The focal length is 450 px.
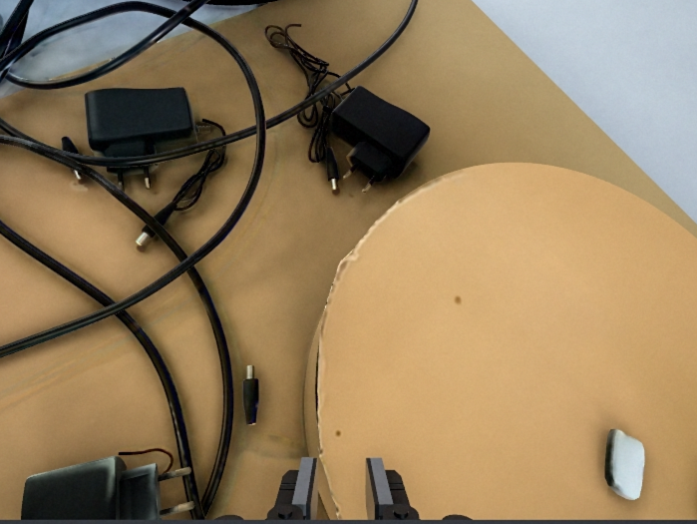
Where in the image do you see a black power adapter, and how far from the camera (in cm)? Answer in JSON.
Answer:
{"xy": [375, 156], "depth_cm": 36.7}

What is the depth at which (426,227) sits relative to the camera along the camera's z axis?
0.28m

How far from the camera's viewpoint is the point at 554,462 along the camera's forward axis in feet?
0.80

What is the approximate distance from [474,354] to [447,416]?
0.04 meters

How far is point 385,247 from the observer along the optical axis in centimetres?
27.3

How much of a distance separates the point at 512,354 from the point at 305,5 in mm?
386

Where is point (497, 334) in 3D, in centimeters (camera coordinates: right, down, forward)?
(8.6, 4.2, 26.5)

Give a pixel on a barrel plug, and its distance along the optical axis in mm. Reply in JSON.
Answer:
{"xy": [249, 408], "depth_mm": 290}

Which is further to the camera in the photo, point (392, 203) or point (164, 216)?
point (392, 203)

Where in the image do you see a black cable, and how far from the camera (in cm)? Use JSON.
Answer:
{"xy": [49, 154], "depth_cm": 31.0}

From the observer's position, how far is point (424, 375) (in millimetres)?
248

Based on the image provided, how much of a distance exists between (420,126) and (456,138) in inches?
2.24

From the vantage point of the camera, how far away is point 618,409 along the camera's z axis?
0.857 ft

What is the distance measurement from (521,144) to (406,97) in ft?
0.39

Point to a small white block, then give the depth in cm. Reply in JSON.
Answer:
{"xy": [622, 451], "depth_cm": 24.5}

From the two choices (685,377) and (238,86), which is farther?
(238,86)

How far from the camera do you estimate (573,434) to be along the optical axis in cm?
25.1

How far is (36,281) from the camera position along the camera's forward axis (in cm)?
30.4

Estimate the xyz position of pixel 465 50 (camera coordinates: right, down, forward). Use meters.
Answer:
(0.120, -0.217, 0.464)

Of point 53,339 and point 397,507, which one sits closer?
point 397,507

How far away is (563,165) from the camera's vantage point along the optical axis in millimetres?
430
